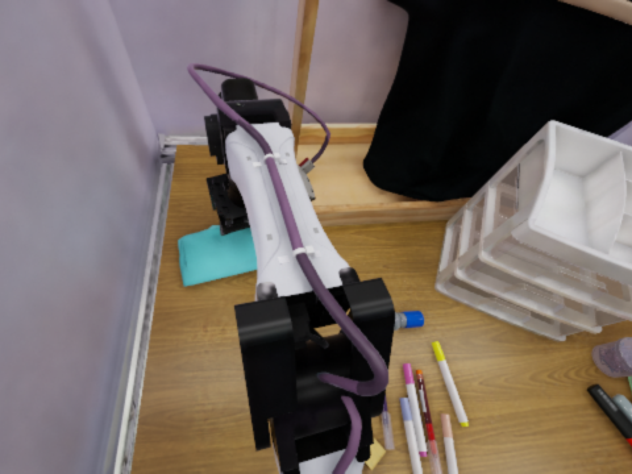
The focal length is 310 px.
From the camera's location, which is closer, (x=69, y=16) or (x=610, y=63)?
(x=69, y=16)

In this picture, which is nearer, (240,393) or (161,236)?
(240,393)

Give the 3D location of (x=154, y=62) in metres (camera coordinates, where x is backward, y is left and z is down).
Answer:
(-0.552, 0.298, -0.320)

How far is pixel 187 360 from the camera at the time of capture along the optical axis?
1.531ft

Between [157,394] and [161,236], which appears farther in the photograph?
[161,236]

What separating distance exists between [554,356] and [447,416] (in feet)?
0.805

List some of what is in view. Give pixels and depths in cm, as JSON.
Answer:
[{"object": "yellow-capped marker pen", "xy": [460, 415], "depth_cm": 49.4}, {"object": "white drawer organizer", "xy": [587, 206], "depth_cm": 47.6}, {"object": "round container", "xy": [610, 358], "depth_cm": 56.4}]

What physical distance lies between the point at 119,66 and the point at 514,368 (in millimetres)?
830

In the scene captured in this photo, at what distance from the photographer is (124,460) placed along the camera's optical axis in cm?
40.9

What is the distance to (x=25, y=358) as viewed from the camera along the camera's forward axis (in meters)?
0.278

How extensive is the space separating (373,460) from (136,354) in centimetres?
38.1

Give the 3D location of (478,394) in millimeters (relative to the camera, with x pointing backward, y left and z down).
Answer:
(-525, -255, 251)

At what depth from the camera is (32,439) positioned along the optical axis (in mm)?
286

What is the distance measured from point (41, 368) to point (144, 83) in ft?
1.707

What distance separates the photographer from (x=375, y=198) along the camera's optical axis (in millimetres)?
684

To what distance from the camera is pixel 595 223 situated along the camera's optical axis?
45.0 cm

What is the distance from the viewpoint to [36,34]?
0.298 meters

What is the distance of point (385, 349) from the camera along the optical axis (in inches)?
7.72
